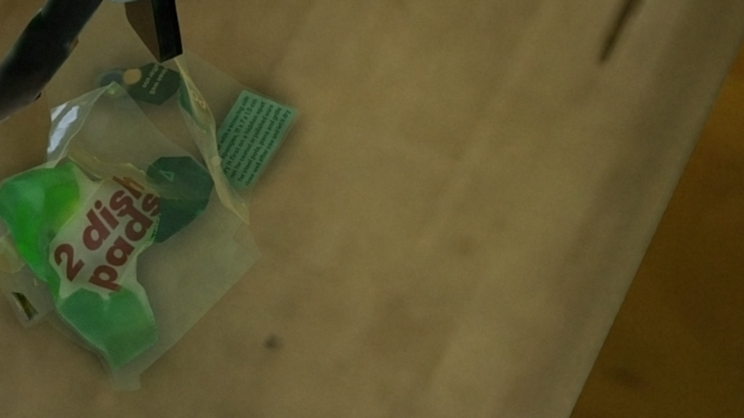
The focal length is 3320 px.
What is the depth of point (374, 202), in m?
1.100
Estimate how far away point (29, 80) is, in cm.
65.3
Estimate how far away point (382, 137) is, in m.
1.113
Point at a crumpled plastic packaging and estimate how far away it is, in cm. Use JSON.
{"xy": [183, 180], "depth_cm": 108.2}
